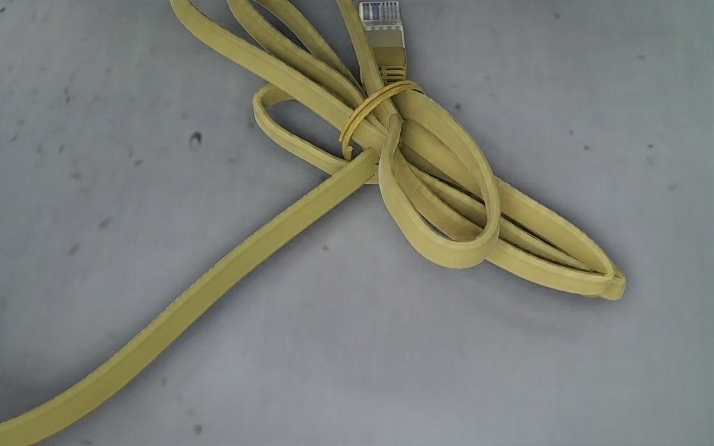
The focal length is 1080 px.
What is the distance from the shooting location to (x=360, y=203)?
0.812 ft

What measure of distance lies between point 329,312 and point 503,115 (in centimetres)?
6.9

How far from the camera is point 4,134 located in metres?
0.261

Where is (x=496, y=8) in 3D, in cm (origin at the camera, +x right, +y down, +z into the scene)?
(3.7, -5.7, 28.3)

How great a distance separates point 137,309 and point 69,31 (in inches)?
3.51

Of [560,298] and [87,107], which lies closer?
[560,298]

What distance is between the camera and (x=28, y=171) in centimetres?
25.5

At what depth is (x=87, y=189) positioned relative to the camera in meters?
0.251

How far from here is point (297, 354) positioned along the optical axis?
0.225m

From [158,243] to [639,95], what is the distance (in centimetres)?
12.2

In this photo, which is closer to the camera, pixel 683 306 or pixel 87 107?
pixel 683 306

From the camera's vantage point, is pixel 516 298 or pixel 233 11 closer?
pixel 516 298

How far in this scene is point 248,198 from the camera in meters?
0.249

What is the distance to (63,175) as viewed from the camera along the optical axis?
254 millimetres

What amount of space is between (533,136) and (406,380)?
0.072 meters

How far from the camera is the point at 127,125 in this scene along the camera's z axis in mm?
262

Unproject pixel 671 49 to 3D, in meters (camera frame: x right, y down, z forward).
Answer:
(0.080, -0.044, 0.274)
